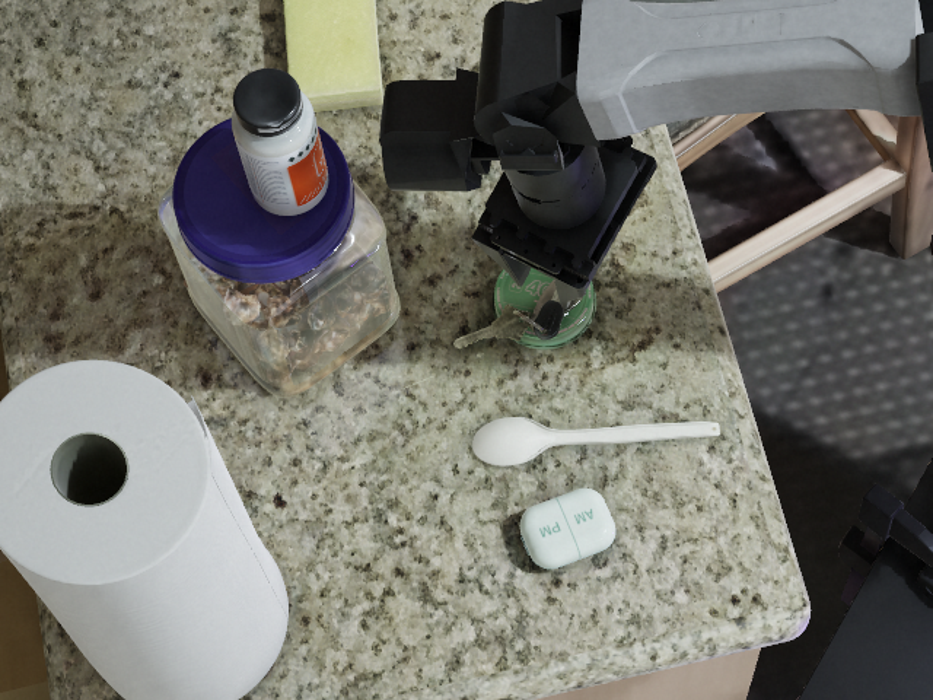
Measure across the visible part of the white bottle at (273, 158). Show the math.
True span ≈ 4.9 cm
Opposite edges: (243, 167), (321, 146)
Span in pixels = sqrt((321 - 243)^2 + (167 - 146)^2) = 81 px
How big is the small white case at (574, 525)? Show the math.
True span ≈ 6.1 cm
Opposite edges: (523, 545), (609, 512)
Span in pixels = sqrt((609 - 523)^2 + (545 - 512)^2) = 92 px
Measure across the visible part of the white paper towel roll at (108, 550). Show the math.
True span ≈ 12.8 cm
Opposite edges: (32, 589), (235, 487)
Span in pixels = sqrt((235 - 32)^2 + (589 - 487)^2) = 227 px
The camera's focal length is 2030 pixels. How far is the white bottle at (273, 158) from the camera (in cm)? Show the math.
Depth = focal length * true span / span in pixels = 2030 * 4.9 / 81 = 122.8 cm
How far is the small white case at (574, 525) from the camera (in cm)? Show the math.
Depth = focal length * true span / span in pixels = 2030 * 6.1 / 92 = 134.6 cm
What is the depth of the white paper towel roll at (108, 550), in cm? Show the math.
Depth = focal length * true span / span in pixels = 2030 * 12.8 / 227 = 114.5 cm
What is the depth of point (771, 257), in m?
2.28
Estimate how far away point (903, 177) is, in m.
2.29
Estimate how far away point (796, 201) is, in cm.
255.3
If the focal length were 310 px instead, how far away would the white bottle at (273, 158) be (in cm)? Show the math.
Depth = focal length * true span / span in pixels = 310 * 4.9 / 81 = 18.8 cm
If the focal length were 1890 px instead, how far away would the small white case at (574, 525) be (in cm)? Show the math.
Depth = focal length * true span / span in pixels = 1890 * 6.1 / 92 = 125.3 cm
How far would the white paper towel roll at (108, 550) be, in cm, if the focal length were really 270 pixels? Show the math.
Depth = focal length * true span / span in pixels = 270 * 12.8 / 227 = 15.2 cm
